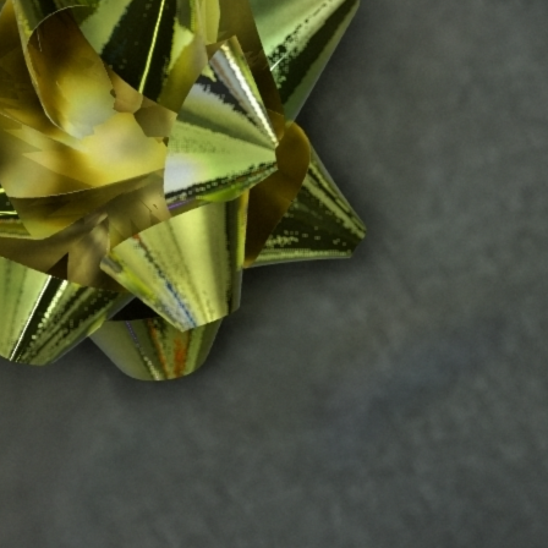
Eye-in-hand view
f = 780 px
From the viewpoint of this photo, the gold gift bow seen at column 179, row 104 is 9cm away.
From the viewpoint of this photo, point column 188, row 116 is 8cm away.
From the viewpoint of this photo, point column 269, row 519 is 12cm away.
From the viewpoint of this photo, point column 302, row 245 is 10cm away.
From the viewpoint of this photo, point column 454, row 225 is 11cm away.
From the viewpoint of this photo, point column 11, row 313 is 9cm away.
